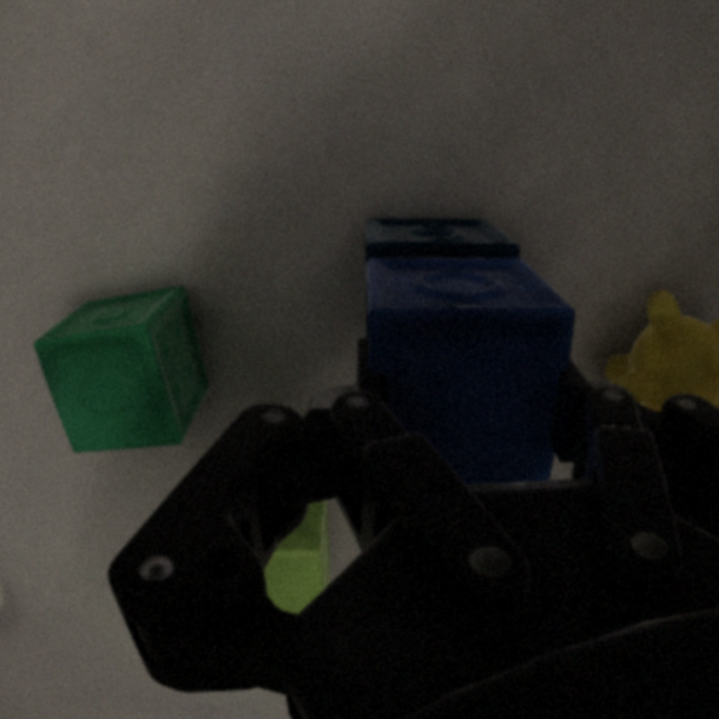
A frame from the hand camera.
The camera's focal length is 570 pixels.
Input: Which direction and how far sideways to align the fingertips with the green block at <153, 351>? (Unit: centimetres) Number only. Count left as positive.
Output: 11
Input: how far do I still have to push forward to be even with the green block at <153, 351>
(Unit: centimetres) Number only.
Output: 3
